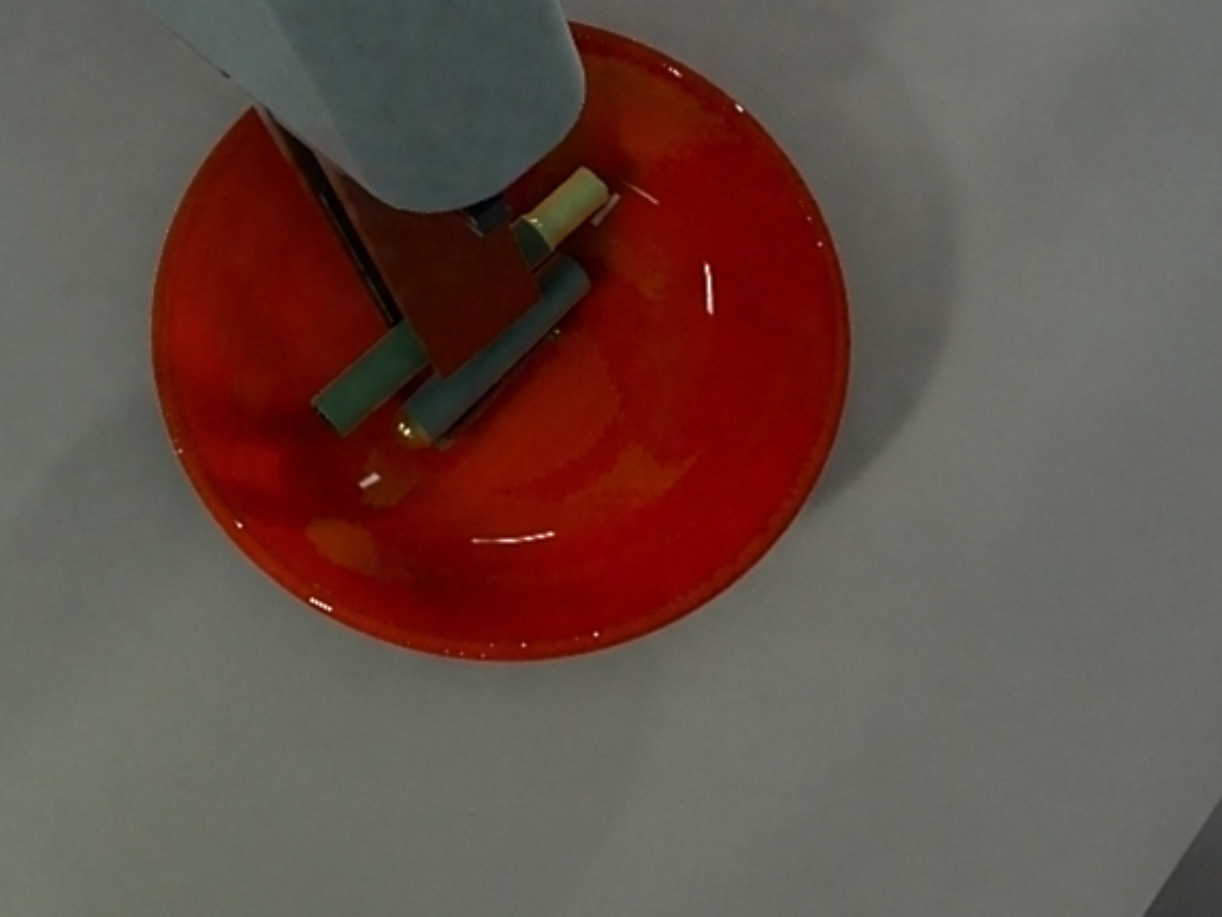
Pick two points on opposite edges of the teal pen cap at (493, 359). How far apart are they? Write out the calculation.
Physical span ≈ 6.0 cm
Edge pixels: (404, 447), (584, 271)
Apparent span = √((584 − 404)² + (447 − 271)²) = 252 px
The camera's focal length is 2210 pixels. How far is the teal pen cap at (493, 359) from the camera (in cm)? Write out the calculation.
Depth = focal length × physical span ÷ apparent span = 2210 × 6.0 ÷ 252 = 52.6 cm
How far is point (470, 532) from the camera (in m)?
0.513
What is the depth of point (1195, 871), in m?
1.317
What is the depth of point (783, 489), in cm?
48.7
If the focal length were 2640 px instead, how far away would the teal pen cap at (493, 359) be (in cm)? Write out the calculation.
Depth = focal length × physical span ÷ apparent span = 2640 × 6.0 ÷ 252 = 62.9 cm
